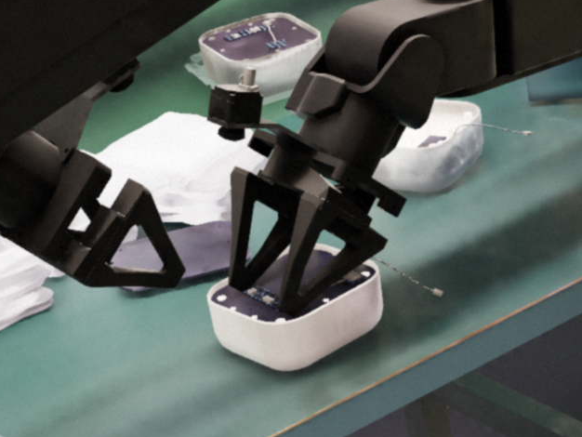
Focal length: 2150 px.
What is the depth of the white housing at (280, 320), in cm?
143.8
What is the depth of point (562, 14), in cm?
147.2
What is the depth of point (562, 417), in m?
2.425
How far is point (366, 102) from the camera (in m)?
1.391
